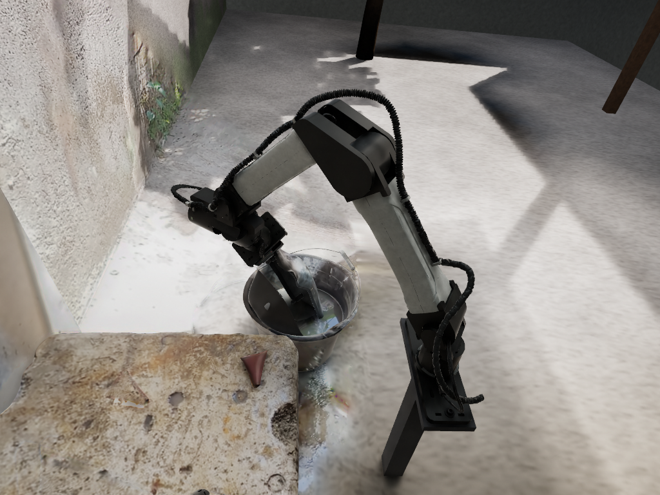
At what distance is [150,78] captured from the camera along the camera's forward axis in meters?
1.809

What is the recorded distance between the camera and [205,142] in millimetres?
2081

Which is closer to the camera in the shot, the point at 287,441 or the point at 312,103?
the point at 312,103

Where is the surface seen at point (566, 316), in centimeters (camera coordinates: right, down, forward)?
(78.3, 22.9, 136.2)

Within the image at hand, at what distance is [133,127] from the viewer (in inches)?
62.65

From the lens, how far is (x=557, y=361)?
121.6 centimetres

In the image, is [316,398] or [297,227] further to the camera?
[297,227]

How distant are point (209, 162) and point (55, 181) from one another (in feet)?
3.061

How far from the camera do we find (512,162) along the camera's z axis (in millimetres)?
2218

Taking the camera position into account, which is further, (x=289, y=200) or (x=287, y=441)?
(x=289, y=200)

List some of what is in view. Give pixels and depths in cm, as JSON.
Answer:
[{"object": "reddish triangular wedge", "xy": [253, 371], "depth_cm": 65.4}]

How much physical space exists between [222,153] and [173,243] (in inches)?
27.45

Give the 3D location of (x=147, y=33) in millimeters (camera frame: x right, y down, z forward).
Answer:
(-782, -921, 1772)

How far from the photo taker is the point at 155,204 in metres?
1.637

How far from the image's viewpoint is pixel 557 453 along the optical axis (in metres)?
1.003

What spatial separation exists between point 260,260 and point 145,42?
1434 mm

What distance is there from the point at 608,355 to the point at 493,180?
40.61 inches

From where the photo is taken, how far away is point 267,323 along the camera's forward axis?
96.9 cm
